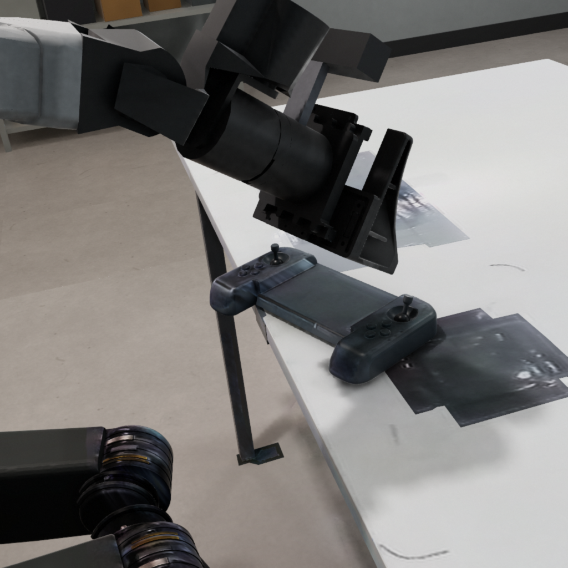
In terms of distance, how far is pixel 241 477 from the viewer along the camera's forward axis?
1.65m

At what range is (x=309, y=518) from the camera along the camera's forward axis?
1.53m

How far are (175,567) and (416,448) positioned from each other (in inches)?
13.19

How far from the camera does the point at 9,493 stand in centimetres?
92.0

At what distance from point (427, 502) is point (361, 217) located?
8.19 inches

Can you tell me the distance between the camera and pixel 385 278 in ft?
2.67

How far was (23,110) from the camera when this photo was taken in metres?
0.45

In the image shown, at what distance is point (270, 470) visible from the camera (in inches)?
65.27

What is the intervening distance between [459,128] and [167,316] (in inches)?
50.15

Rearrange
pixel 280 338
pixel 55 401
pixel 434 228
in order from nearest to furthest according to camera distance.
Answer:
pixel 280 338, pixel 434 228, pixel 55 401

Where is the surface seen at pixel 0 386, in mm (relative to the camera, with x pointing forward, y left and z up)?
(2028, 752, -273)

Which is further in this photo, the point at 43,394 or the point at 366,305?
the point at 43,394

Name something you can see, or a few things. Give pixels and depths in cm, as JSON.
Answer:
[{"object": "black controller", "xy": [290, 289], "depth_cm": 78.7}]

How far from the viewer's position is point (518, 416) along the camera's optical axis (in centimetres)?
60.6

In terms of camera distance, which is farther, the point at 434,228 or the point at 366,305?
the point at 434,228

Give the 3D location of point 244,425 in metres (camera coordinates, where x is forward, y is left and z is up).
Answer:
(1.647, 0.084, -0.305)

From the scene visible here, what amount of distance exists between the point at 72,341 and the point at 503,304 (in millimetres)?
1663

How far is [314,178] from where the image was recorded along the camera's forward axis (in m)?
0.55
